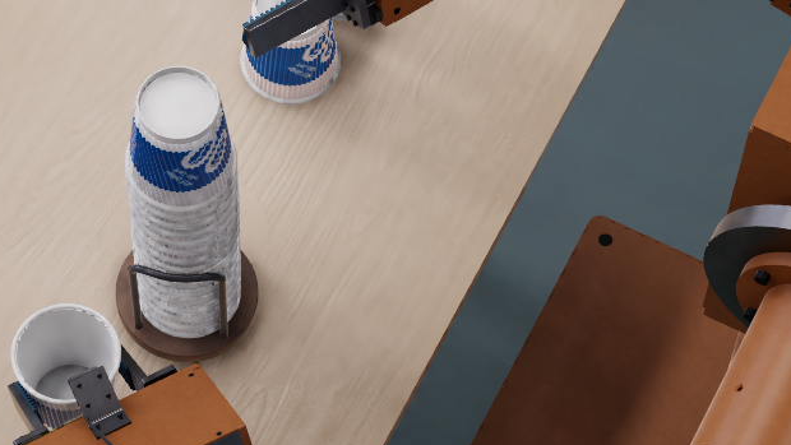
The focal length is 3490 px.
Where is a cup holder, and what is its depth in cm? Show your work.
Location: (244, 318)
Endpoints: (117, 306), (257, 304)
Size in pixels = √((257 - 117)² + (306 - 304)²) = 140 px
Actual size ≈ 10.6 cm
Distance from the camera = focal length × actual size / size in pixels = 3490 × 10.6 / 140 = 264.2 cm
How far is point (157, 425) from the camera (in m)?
2.450
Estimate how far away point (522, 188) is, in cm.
271.8
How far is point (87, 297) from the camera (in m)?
2.666
